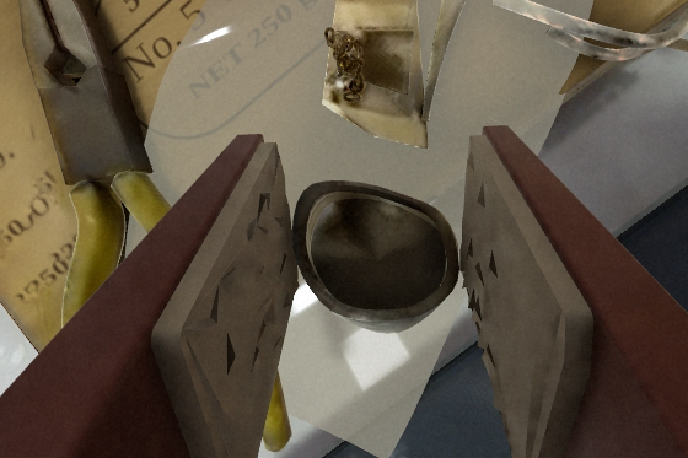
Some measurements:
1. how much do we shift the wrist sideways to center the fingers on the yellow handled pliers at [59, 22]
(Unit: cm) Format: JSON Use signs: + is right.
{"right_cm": -8.4}
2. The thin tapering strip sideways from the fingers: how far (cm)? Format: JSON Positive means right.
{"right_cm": 1.9}
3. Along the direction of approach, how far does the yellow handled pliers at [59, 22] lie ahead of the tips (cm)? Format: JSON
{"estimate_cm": 8.1}
